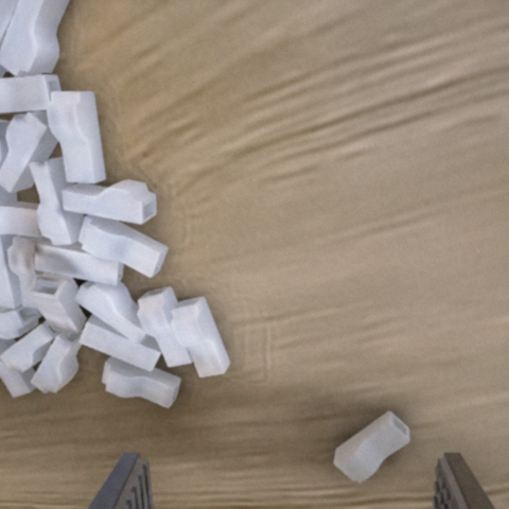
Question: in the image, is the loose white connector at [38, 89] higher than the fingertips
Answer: yes

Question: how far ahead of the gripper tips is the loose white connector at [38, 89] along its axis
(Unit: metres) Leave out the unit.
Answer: 0.019

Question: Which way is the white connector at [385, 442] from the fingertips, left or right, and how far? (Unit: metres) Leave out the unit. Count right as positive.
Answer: +0.031

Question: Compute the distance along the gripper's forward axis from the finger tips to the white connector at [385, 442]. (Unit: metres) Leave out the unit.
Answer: 0.005

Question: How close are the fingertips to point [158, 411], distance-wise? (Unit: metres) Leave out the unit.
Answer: 0.060

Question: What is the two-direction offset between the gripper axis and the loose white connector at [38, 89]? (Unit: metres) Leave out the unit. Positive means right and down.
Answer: -0.074, -0.113

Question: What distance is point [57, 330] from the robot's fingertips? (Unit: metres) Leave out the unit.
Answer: 0.094

